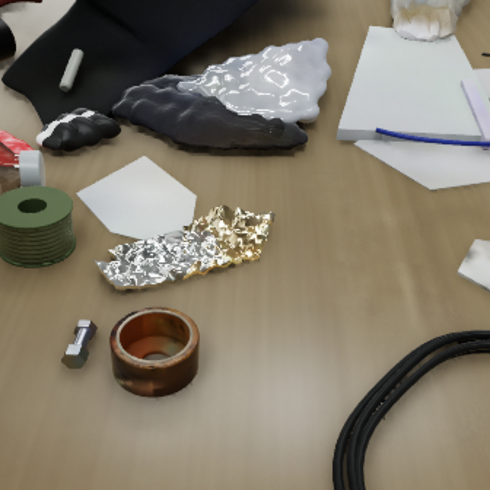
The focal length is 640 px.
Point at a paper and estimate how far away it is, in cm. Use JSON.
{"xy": [153, 196], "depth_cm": 50.0}
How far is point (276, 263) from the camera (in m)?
0.453
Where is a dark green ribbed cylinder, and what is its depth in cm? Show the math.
Location: (19, 212)
Opposite edges: (30, 186), (36, 268)
Apparent span = √((36 − 30)² + (268 − 186)²) = 82 px
Actual span ≈ 5.7 cm
Depth = focal length × actual span / apparent span = 640 × 5.7 / 82 = 44.5 cm
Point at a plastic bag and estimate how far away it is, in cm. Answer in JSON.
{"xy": [258, 91], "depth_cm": 59.8}
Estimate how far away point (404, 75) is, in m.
0.720
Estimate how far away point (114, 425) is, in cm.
33.4
